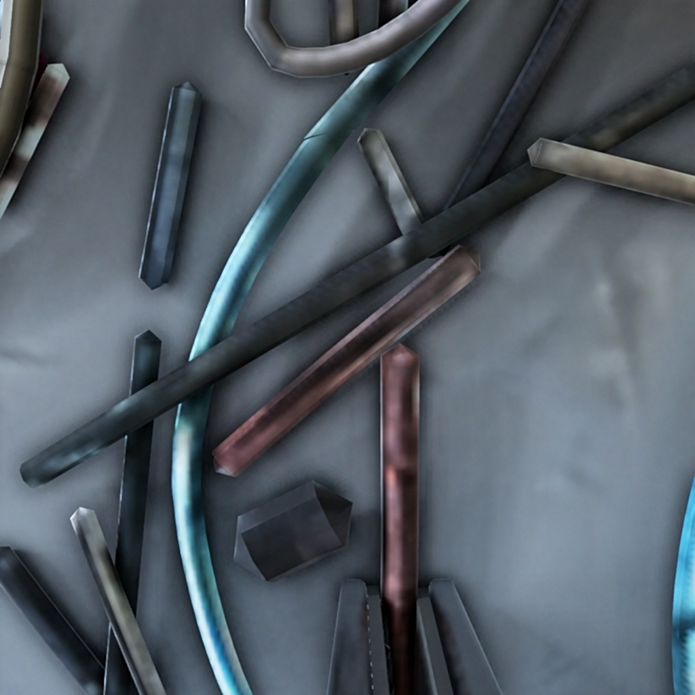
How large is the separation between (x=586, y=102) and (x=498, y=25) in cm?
1.8

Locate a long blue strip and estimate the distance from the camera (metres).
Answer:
[290,182], 0.095 metres

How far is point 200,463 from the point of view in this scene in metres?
0.101

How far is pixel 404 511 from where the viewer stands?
10.2 cm

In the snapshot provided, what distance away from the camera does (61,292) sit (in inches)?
4.08

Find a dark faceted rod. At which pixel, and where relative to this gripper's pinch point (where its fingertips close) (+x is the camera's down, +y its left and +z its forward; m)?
(138,438), offset (-0.038, 0.041, -0.009)

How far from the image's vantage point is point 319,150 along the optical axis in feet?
0.310

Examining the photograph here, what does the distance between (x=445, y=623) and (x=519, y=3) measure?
94 millimetres

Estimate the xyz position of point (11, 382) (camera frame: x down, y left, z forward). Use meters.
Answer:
(0.006, 0.055, 0.105)

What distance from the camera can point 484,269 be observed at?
4.06 inches

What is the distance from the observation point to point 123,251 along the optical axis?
103 mm

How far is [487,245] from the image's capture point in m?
0.103

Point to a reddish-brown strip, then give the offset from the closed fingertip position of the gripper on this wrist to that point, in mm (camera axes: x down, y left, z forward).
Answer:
[402,382], offset (-46, 0, -12)

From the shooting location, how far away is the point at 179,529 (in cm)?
10.1

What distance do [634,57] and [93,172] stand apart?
0.280ft

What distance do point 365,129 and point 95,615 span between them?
0.092 meters

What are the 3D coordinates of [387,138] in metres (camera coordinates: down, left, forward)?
(-0.032, -0.006, 0.101)
